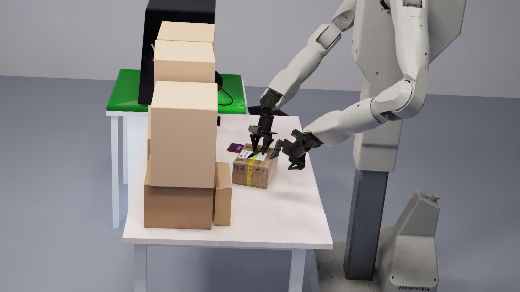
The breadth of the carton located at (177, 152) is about 0.23 metres.
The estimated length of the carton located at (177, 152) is 0.40 metres.
